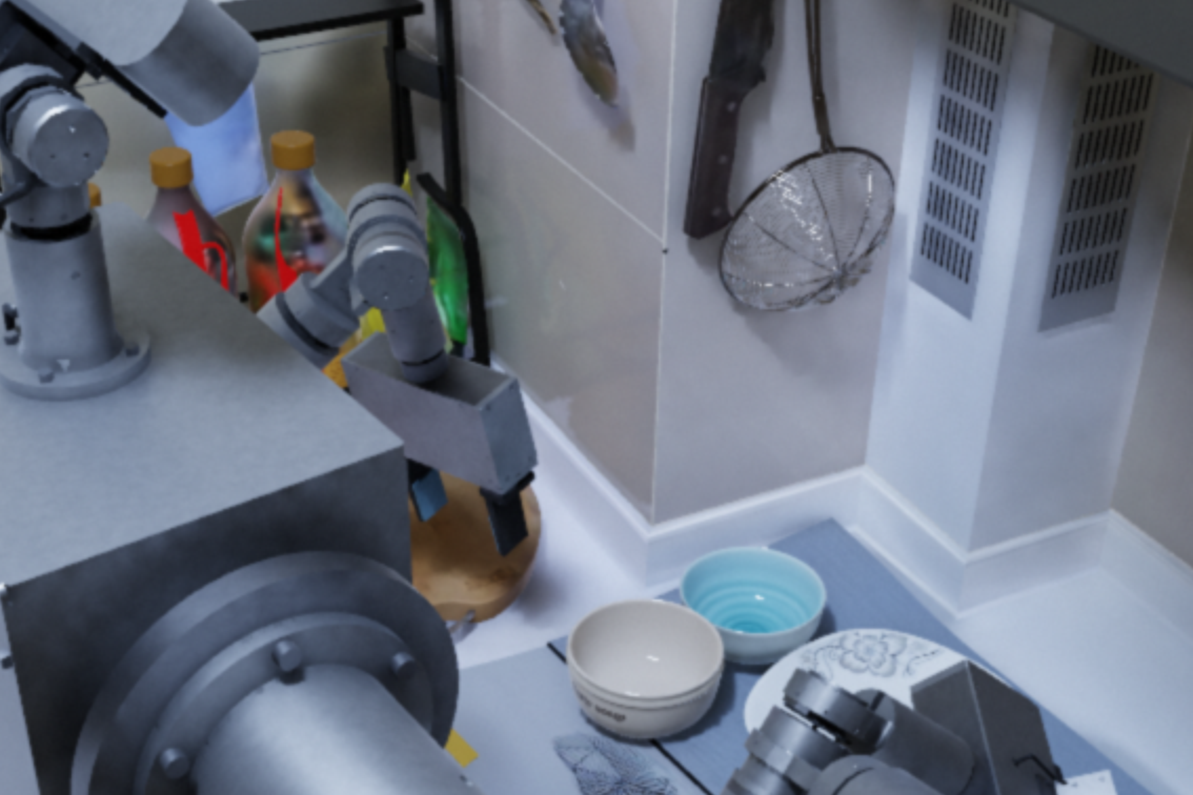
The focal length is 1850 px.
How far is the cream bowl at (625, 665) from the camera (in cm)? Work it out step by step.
Real size ≈ 12.1 cm
Opposite edges: (568, 668), (723, 668)
Size in pixels = 723 - 568 = 155 px
Distance from the camera = focal length × real size / size in pixels = 1850 × 12.1 / 155 = 144.4 cm
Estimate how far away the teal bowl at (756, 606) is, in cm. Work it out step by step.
Real size ≈ 9.1 cm
Opposite edges: (716, 628), (800, 561)
Size in pixels = √((800 - 716)² + (628 - 561)²) = 107 px
Distance from the camera = focal length × real size / size in pixels = 1850 × 9.1 / 107 = 157.3 cm
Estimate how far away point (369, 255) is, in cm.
125.4
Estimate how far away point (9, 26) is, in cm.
76.0
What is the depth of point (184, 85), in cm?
69.3
